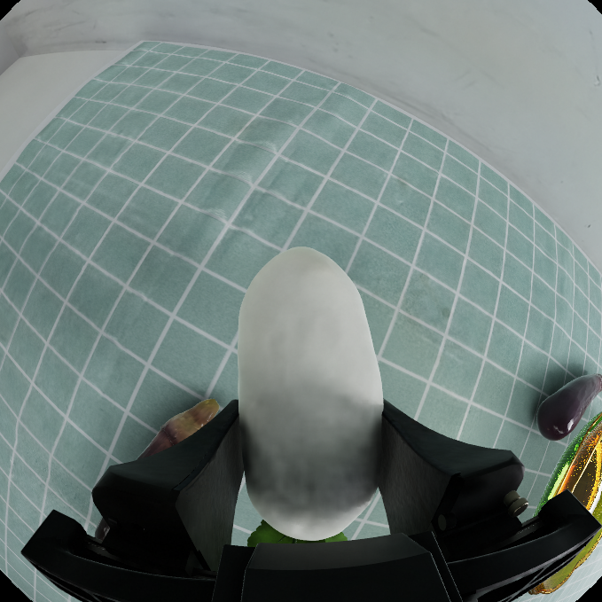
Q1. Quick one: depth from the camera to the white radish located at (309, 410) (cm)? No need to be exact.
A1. 8 cm

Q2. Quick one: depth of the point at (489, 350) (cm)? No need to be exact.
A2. 20 cm

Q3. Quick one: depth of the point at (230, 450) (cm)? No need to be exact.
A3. 8 cm

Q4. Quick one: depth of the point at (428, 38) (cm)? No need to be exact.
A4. 17 cm

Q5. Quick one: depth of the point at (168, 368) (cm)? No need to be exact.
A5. 17 cm

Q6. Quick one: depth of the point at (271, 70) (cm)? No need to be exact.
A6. 25 cm

